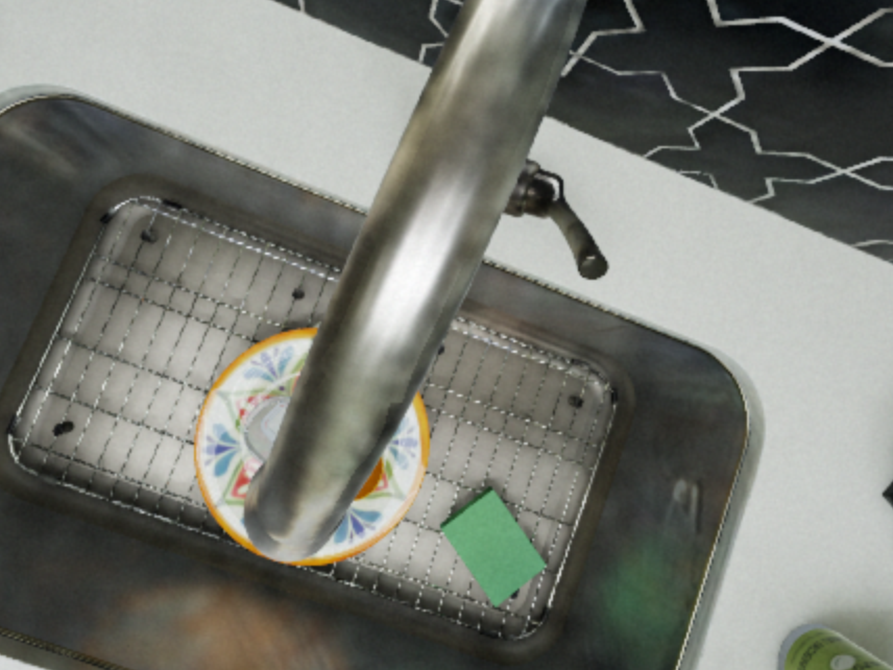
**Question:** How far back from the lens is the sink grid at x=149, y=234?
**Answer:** approx. 674 mm

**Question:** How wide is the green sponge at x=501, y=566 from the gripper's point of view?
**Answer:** approx. 76 mm

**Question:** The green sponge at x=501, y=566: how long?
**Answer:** approx. 115 mm

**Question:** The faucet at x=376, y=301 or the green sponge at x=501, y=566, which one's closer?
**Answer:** the faucet

